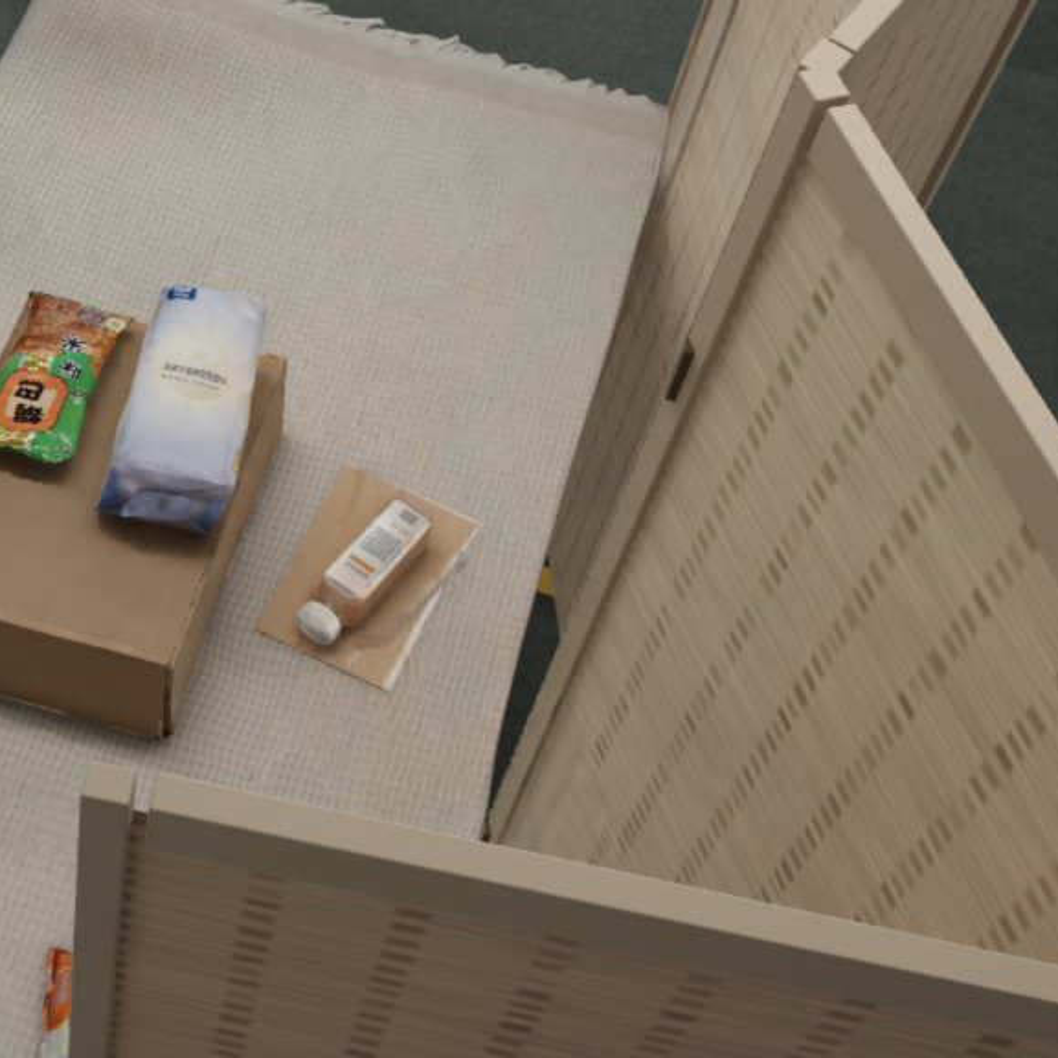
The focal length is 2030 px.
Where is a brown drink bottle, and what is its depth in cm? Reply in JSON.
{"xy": [351, 579], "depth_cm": 186.7}
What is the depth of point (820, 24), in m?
1.821
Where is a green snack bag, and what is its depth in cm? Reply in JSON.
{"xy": [37, 366], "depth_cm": 183.3}
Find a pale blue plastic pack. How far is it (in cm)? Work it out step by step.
Position in the image: (182, 483)
Opposite edges: (156, 523), (224, 292)
Apparent size = √((224 - 156)² + (523 - 292)²) = 241 px
Real size ≈ 21.7 cm
Depth = focal length · real size / apparent size = 2030 · 21.7 / 241 = 182.8 cm
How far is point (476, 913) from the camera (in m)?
0.741
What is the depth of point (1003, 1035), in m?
0.766
